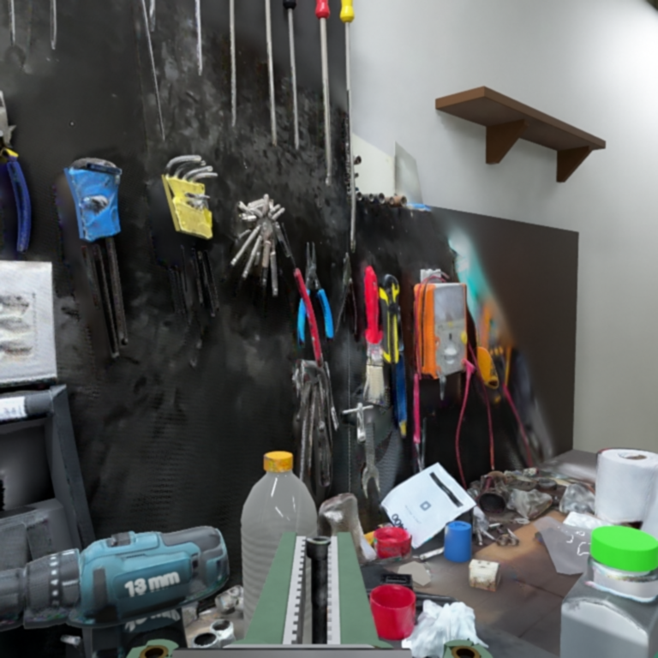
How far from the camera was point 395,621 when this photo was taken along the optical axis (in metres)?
0.66

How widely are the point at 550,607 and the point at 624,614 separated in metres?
0.39

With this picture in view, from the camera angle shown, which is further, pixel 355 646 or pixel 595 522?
pixel 595 522

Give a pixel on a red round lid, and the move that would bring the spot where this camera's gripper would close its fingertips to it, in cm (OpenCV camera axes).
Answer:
[383, 536], offset (8.6, 23.2, 70.3)

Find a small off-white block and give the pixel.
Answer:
[485, 580]

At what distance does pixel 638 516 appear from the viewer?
95.4cm

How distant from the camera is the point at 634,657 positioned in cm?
38.3

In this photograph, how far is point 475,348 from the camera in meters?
1.10

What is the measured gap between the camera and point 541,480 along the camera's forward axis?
118.9cm

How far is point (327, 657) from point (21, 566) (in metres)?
0.56

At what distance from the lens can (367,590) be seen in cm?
74.6

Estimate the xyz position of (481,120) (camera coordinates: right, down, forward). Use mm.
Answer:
(285, -389, 1118)

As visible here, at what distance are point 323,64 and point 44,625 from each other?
70.7 centimetres

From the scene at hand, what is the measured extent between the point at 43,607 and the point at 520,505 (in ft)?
2.75

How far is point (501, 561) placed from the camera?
0.86 m

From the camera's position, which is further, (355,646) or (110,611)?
(110,611)

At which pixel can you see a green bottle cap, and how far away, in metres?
(628,556), 0.400 metres

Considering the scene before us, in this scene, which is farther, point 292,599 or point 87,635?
point 87,635

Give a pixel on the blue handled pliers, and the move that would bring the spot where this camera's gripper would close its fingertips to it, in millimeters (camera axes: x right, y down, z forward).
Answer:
(26, 217), offset (-281, -187, 362)

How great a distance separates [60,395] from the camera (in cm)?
58.1

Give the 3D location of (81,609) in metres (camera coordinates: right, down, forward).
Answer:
(-0.168, 0.191, 0.408)
